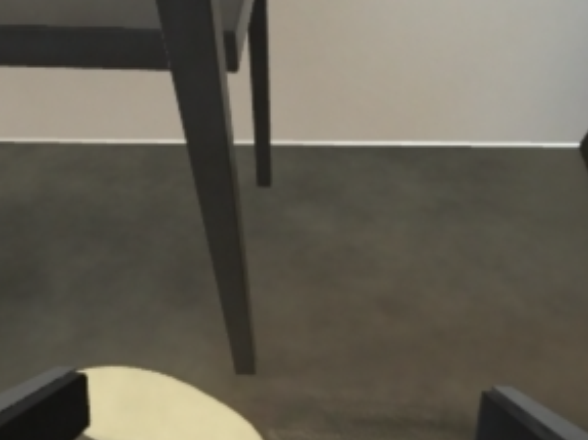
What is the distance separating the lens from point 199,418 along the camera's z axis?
430 millimetres

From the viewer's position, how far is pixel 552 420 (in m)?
0.060

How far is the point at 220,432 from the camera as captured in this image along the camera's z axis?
416 mm

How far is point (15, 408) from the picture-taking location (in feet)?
0.183

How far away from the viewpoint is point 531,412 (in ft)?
0.205

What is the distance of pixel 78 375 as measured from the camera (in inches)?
2.83

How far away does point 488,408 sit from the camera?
70 millimetres
